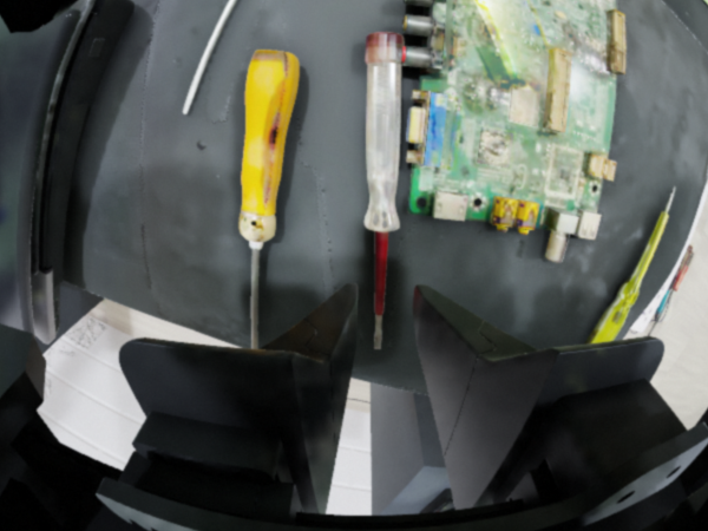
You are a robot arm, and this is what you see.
**Question:** The large green circuit board at <495, 119> is less than 24 cm from camera, true?
**Answer:** yes

**Question:** Pixel <483, 63> is less than 15 cm from camera, true?
**Answer:** yes

**Question:** Pixel <655, 65> is less than 5 cm from camera, true?
**Answer:** no

**Question:** The yellow handled screwdriver at <266, 144> is less than 7 cm from camera, true?
**Answer:** no

**Question:** Pixel <489, 294> is less than 23 cm from camera, true?
**Answer:** yes

**Question:** Pixel <143, 282> is less than 36 cm from camera, true?
**Answer:** yes

**Question:** What's the camera's distance to pixel <341, 261>? Give it in cm. Roughly is fine. Tell me briefly.
**Answer:** It's roughly 15 cm from the lens.

